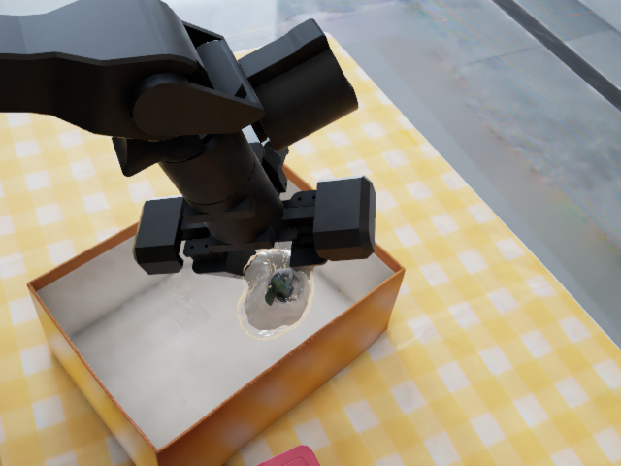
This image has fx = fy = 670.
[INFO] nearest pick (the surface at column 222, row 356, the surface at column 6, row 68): surface at column 6, row 68
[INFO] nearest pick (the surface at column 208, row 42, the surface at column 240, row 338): surface at column 208, row 42
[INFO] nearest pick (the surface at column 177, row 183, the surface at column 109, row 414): surface at column 177, row 183
